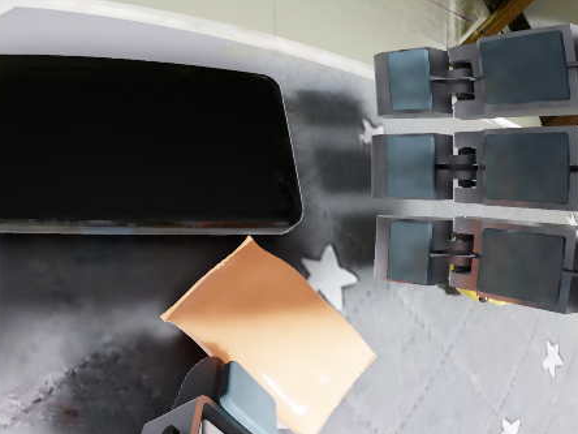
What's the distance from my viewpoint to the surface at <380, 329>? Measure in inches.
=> approximately 6.7 in
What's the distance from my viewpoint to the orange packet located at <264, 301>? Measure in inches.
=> approximately 5.1 in
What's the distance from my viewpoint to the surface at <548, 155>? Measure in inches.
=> approximately 4.3 in
